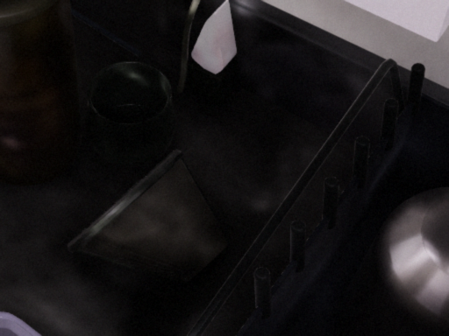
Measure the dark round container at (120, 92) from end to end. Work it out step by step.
True size ≈ 9.2 cm
Edge pixels: (130, 61), (130, 167)
Size in pixels = 167 − 61 = 106 px
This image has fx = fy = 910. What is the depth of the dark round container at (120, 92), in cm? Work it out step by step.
Distance = focal length × true size / size in pixels = 910 × 9.2 / 106 = 79.0 cm
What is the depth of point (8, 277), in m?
0.721
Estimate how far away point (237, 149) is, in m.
0.810
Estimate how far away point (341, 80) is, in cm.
76.6
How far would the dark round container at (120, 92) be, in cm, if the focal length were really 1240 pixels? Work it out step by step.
Distance = focal length × true size / size in pixels = 1240 × 9.2 / 106 = 107.6 cm
